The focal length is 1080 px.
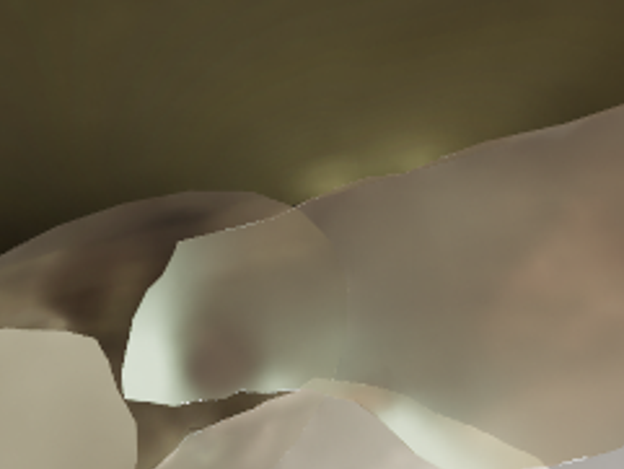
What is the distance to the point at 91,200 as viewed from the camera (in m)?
0.297

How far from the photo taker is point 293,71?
0.274 meters

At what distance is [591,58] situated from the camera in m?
0.289

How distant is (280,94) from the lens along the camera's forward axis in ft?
0.916

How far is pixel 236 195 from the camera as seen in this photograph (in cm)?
28.0

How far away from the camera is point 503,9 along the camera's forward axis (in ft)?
0.888

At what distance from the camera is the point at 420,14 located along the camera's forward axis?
26.7 centimetres

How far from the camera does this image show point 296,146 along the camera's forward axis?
29.5cm
